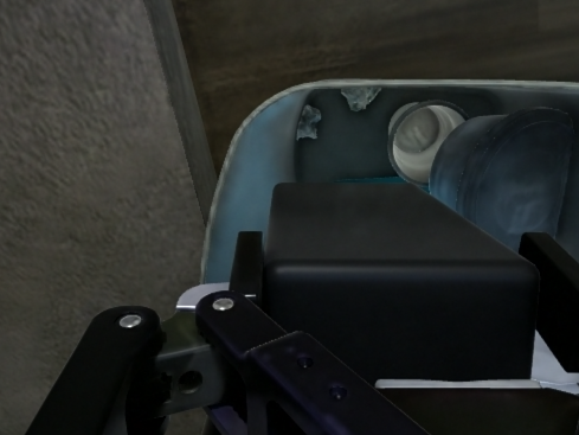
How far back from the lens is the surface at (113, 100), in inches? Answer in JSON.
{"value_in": 20.3}

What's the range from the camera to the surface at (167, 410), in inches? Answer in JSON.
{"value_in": 4.5}

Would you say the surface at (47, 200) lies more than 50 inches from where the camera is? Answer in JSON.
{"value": false}

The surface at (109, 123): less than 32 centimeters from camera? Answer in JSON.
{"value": false}

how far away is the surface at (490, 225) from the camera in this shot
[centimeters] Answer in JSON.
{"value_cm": 40.2}

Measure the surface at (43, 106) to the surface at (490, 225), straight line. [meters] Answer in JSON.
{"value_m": 0.412}

